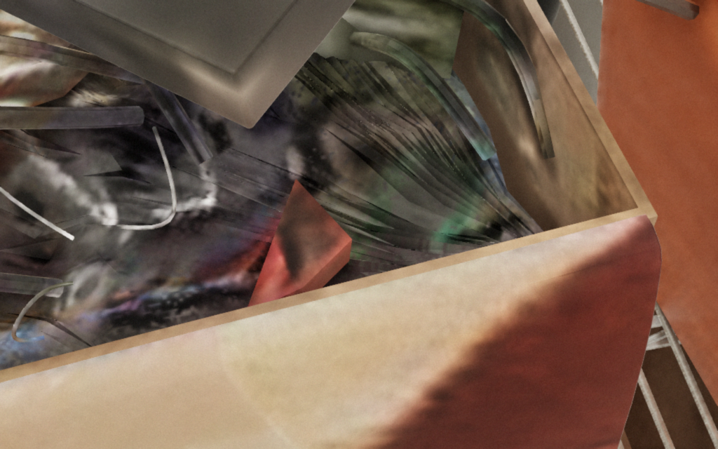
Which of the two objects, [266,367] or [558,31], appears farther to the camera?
[558,31]

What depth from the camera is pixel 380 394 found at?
281 mm

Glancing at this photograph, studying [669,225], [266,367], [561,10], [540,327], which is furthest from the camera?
[561,10]

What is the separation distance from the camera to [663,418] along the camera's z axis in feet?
3.392

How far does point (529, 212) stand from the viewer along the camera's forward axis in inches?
14.23

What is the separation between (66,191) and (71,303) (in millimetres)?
38

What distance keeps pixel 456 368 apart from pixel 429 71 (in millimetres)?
86

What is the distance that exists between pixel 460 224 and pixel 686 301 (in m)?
0.177

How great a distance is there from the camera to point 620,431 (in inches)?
12.92

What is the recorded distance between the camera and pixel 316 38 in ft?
0.835

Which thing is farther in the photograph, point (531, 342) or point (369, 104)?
point (369, 104)

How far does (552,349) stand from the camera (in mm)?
292

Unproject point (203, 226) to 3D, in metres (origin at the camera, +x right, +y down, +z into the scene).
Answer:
(-0.042, 0.001, 0.330)

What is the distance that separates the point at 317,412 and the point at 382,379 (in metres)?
0.017

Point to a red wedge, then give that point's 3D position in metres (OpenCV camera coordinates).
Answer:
(306,256), at (-0.013, 0.008, 0.302)

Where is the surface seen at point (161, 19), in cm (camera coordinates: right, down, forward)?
(-3.9, -4.0, 23.9)

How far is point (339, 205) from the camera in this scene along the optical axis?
344 mm

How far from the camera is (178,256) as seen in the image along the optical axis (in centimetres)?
32.2
